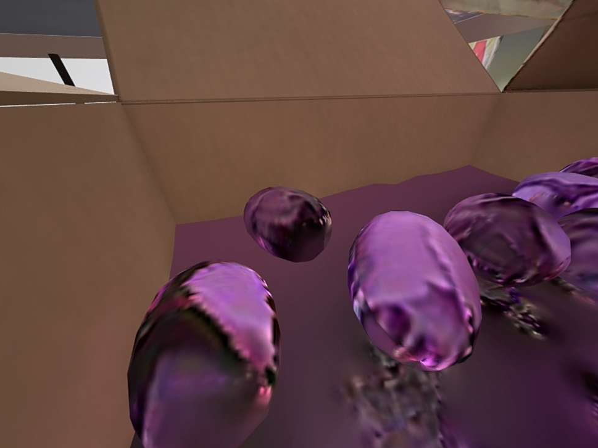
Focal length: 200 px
Is the distance from the camera to the point at (315, 321) greater than the distance to the point at (215, 68)?
=> no
What's the straight distance from the point at (405, 384) over to the point at (215, 68)?
=> 16.2 cm
Tell me how far it is between the point at (552, 116) and the point at (234, 16).
=> 25.0 cm
Which has the lower depth value, the point at (552, 116) or the point at (234, 16)?
=> the point at (234, 16)
In this picture, how far from the camera is the point at (404, 137)?
=> 16.2 cm
Could you check if the point at (405, 384) is closer to the camera than 3.9 cm?
=> no
How far back from the lens is the point at (261, 122)?
=> 11.8 cm
